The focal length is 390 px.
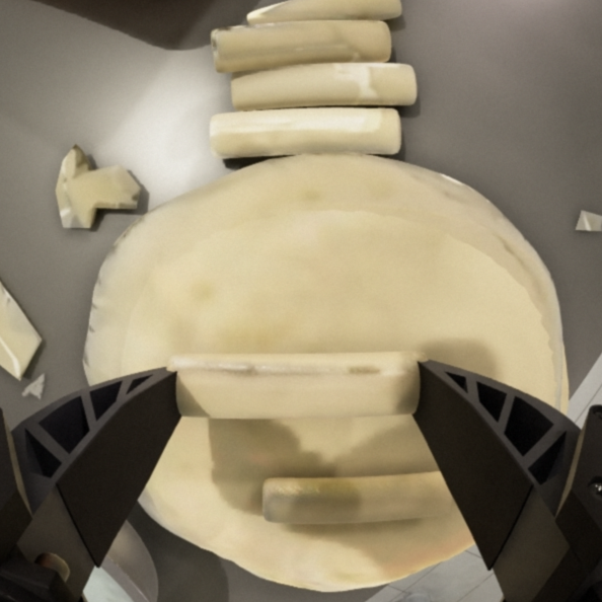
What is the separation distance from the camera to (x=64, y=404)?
0.255 ft

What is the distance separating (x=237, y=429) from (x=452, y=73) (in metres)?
0.19

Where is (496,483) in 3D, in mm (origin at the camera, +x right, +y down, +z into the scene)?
(39, 36, 65)

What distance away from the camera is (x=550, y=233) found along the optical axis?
0.17 meters

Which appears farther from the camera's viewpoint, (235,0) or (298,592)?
(298,592)

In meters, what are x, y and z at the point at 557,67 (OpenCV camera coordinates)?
(0.144, -0.129, 0.155)

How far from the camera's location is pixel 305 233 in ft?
0.46

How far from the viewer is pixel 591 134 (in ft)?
0.53

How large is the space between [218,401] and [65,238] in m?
0.13

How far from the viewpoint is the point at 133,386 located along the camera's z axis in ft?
0.32

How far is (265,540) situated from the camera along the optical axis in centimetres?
15.8

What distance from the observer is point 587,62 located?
153 millimetres

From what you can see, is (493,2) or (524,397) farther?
(493,2)

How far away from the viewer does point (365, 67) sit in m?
0.14

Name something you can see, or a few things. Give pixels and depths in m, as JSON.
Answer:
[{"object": "pale roll", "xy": [213, 398], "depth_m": 0.108}]

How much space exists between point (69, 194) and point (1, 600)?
0.18 meters

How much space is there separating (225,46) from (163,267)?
94 millimetres
